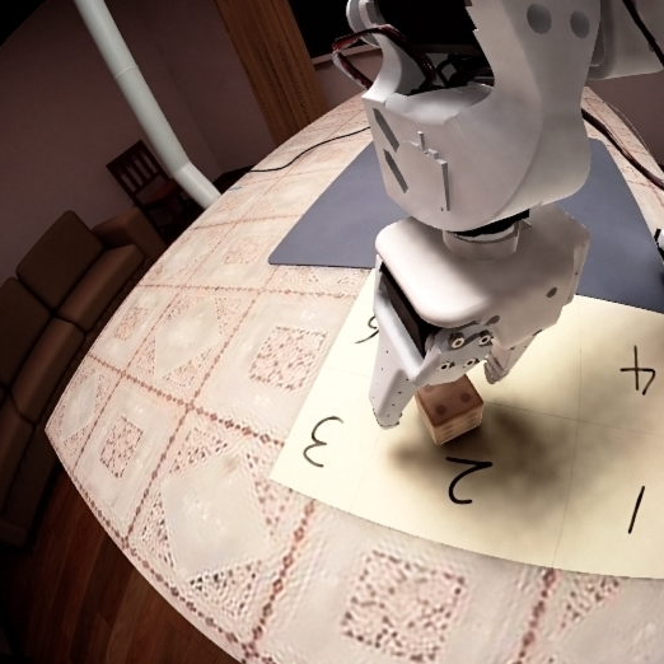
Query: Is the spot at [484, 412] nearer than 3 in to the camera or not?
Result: no
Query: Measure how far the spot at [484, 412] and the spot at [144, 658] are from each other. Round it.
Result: They're about 59 in apart.
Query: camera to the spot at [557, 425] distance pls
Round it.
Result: 6 in or so.
